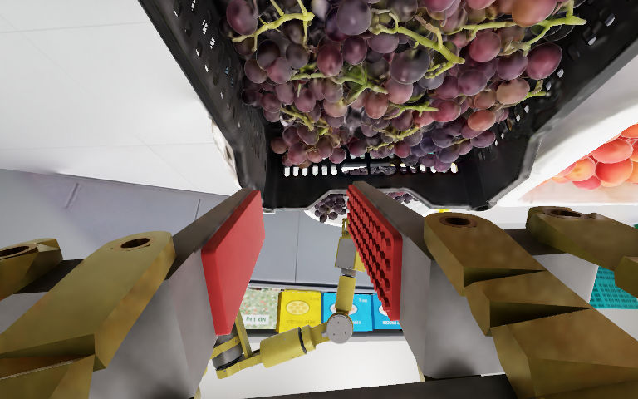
(1) From the wrist camera view, how far is pixel column 360, row 36 from the fingertips? I need it in meters.
Solution: Roughly 0.197m.
(2) How far should the end effector advance along its axis to be level with pixel column 416, row 188? I need it in meters.
Solution: Roughly 0.308m.
(3) how much do i slide the jaws over and up or down so they're lined up on pixel column 237, row 21
I need it in meters.
Solution: Left: 0.056m, up: 0.124m.
